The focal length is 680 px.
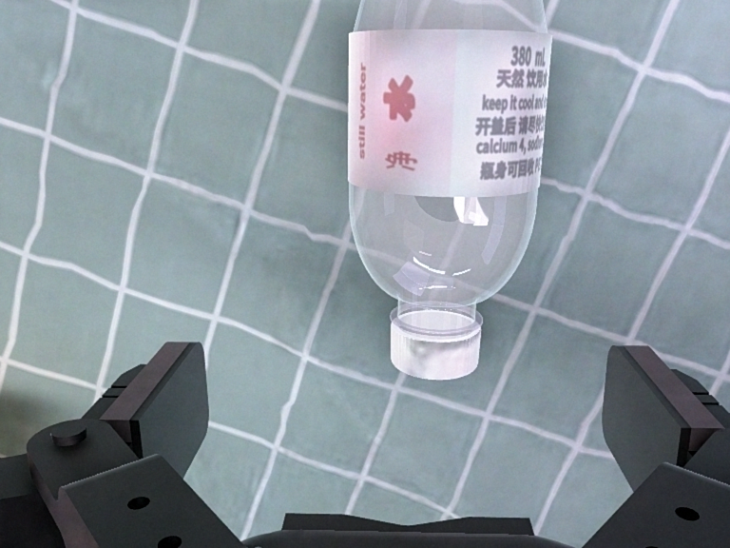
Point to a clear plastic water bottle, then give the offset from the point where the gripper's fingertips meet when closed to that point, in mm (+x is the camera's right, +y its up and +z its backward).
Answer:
(468, 221), offset (20, 37, -40)

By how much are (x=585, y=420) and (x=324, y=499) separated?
0.366 ft

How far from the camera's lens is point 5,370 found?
275mm

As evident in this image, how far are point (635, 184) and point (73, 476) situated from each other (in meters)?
0.21

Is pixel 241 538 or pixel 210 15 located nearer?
pixel 210 15

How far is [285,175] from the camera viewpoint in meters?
0.25

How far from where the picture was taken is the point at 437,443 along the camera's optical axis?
0.903ft

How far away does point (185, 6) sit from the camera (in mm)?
235

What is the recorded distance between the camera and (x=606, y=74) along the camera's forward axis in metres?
0.23

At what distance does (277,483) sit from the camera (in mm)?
287

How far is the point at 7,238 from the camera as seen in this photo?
0.26 m

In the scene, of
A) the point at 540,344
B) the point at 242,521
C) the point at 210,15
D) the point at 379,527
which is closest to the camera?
the point at 379,527

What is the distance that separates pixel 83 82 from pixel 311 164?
0.281 ft

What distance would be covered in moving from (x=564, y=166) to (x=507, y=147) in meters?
0.06

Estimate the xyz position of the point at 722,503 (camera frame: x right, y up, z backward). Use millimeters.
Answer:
(40, -26, -77)

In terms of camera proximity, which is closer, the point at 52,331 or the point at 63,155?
the point at 63,155

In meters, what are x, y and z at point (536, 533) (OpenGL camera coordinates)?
(0.072, -0.109, -0.286)

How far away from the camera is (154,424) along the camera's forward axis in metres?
0.12
